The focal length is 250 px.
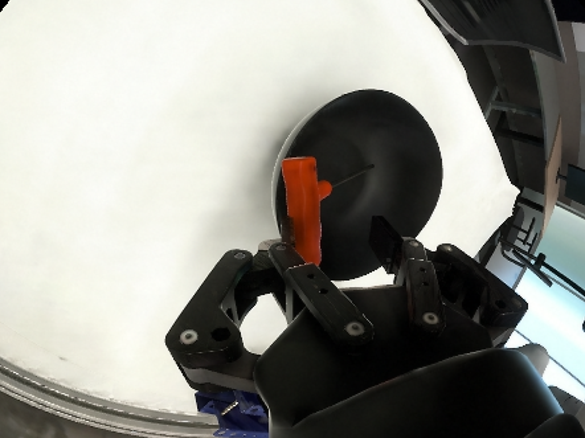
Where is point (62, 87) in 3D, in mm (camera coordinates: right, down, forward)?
(-183, -108, 123)

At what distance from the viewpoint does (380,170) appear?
0.268 meters

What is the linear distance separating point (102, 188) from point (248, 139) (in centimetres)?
13.4

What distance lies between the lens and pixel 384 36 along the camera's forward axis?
0.689 feet

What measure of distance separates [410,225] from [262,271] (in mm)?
201

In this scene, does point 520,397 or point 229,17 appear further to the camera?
point 229,17

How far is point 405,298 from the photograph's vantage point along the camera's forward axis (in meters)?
0.084

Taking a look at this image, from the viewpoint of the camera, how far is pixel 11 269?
138 mm

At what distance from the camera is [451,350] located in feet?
0.196

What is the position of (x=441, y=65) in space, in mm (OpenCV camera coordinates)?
(186, -196, 240)

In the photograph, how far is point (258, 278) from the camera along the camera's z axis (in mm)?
109

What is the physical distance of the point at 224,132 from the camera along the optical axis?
0.654 feet

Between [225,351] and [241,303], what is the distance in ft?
0.158

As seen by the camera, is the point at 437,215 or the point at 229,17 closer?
the point at 229,17

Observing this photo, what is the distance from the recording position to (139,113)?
0.535ft

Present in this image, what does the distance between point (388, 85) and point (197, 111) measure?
0.663 ft

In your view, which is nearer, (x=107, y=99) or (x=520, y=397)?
(x=520, y=397)
